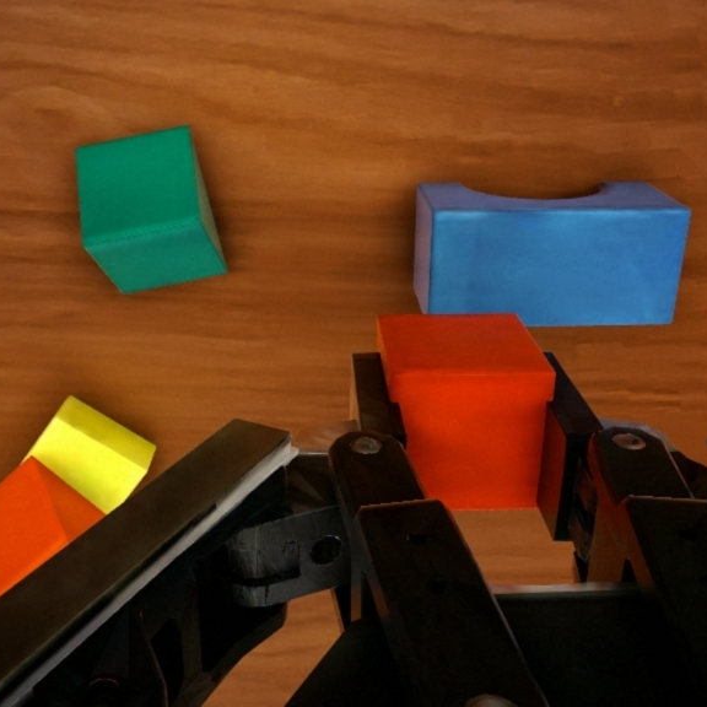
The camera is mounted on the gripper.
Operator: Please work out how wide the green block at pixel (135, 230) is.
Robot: 31 millimetres
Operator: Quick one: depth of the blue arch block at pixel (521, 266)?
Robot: 196 millimetres
